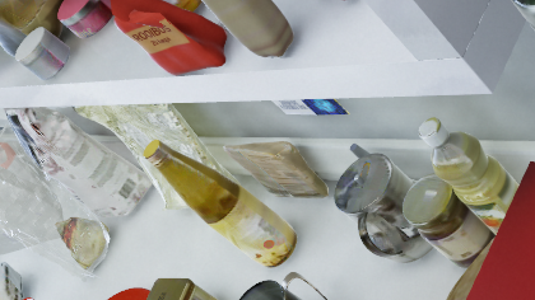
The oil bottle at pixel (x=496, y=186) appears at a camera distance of 110 cm.
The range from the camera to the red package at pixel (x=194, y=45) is 81 cm.
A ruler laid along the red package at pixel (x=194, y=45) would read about 10 cm.
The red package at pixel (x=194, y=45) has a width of 6 cm.
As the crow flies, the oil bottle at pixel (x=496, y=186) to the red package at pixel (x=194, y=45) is 43 cm.
